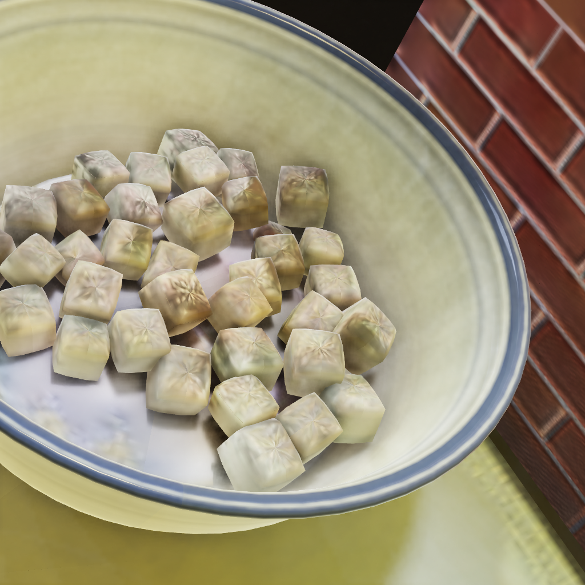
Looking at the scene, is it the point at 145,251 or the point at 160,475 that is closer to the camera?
the point at 160,475

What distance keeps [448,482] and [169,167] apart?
0.479 feet

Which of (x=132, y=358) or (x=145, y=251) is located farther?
(x=145, y=251)

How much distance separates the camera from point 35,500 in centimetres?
31.2

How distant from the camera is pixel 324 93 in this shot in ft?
1.179

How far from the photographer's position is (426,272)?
343 millimetres

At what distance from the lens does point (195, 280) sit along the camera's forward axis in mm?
307

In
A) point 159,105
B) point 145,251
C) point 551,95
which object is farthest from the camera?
point 551,95

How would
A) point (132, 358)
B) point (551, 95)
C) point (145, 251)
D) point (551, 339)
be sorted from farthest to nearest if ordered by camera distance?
point (551, 339), point (551, 95), point (145, 251), point (132, 358)

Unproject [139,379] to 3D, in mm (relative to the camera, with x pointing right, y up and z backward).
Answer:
(-43, -25, -300)

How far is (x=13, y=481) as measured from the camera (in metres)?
0.314

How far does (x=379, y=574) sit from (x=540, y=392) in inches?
43.29

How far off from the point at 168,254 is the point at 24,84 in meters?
0.074

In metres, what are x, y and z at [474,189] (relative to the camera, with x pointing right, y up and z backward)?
(0.058, 0.033, -0.336)

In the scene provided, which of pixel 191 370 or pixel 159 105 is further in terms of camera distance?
pixel 159 105

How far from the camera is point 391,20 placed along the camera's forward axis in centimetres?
79.7

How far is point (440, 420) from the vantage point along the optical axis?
0.936 ft

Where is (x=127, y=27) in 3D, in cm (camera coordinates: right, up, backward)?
(-5.3, 8.6, -34.3)

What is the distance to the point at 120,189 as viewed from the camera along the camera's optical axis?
32.2 centimetres

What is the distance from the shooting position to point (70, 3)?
32.9 cm

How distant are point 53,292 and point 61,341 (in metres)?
0.026

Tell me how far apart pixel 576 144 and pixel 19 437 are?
3.722 feet
